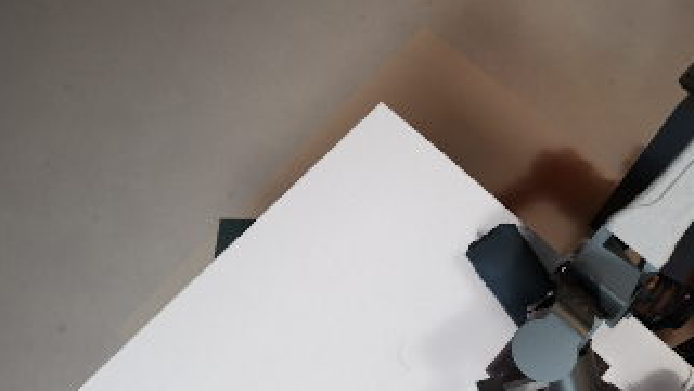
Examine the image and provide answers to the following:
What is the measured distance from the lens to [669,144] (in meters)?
0.711

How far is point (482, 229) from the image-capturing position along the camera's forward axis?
0.610 m

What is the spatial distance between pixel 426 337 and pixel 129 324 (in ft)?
4.398

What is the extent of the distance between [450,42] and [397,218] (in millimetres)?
1190

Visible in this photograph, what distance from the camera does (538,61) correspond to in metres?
1.503

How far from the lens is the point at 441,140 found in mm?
1516

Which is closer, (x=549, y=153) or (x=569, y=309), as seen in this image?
(x=569, y=309)

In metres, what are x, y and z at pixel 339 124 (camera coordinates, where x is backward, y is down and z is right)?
(-1.661, -0.239, 0.012)

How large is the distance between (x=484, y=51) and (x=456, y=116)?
10.84 inches

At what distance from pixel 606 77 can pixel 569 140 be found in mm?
274

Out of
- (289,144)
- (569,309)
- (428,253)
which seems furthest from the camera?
(289,144)

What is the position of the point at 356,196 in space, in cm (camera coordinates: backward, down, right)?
(-69.3, 0.5, 2.8)

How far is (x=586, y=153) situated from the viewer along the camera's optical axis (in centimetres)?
133.0

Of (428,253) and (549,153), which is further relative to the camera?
(549,153)

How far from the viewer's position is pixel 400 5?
1.763m

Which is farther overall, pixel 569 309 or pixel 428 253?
pixel 428 253

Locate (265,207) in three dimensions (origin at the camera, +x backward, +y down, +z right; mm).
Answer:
(-1635, 55, -239)

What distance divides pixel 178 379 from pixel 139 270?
1103mm

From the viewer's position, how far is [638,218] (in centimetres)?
33.4

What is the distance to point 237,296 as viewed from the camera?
0.696 m

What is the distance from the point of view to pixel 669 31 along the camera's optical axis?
4.547ft

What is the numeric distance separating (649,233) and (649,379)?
28.1 centimetres

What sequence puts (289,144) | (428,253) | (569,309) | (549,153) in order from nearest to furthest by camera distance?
(569,309)
(428,253)
(549,153)
(289,144)
